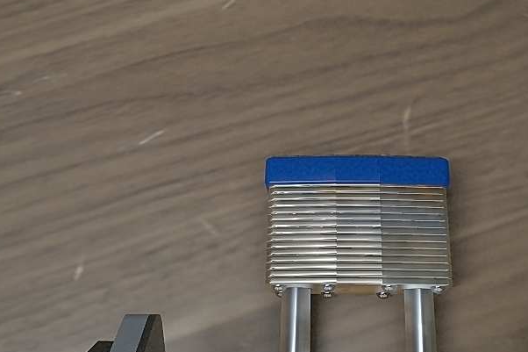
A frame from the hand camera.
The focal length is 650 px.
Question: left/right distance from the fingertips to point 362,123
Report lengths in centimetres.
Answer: Right 0.8 centimeters

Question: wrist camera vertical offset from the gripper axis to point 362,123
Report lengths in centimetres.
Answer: Up 1.4 centimeters

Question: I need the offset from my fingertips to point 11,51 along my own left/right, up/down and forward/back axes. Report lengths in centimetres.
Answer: Left 11.4 centimeters, then up 3.2 centimeters, then forward 10.2 centimeters

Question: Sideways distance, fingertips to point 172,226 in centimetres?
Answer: Left 5.2 centimeters

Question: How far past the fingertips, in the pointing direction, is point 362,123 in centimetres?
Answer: Roughly 8.0 centimeters

